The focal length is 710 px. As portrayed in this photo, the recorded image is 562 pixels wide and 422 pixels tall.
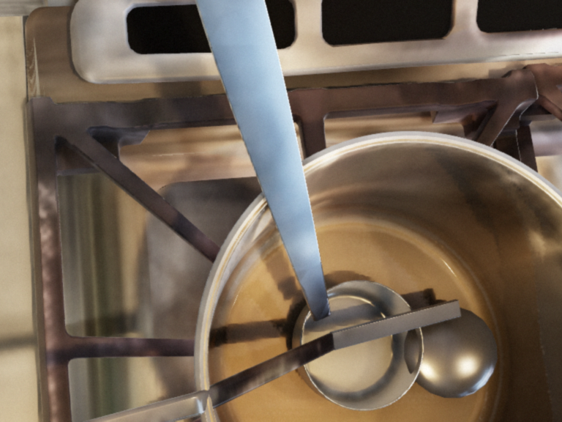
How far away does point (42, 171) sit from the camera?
35.5 centimetres

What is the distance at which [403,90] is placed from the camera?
0.393 metres

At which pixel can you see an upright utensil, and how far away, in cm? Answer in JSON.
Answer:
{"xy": [260, 75], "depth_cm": 23.2}

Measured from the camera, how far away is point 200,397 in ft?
0.806

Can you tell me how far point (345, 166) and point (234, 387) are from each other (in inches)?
3.94

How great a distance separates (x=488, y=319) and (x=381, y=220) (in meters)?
0.076

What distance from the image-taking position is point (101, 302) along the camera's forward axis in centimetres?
40.9

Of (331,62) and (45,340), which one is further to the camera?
(331,62)

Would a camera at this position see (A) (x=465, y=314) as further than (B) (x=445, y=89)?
No

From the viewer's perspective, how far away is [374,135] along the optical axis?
27.7 centimetres

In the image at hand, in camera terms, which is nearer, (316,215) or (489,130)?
(316,215)

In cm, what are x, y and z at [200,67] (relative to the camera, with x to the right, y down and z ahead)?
(-4.3, -7.5, 37.3)

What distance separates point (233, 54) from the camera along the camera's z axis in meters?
0.225

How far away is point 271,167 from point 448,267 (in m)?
0.159

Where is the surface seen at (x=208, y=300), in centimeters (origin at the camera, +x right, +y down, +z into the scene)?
(-2.6, 3.2, 25.4)

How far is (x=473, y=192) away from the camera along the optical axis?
0.316 metres

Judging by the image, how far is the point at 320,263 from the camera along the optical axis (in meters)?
0.289

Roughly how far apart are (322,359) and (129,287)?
5.23 inches
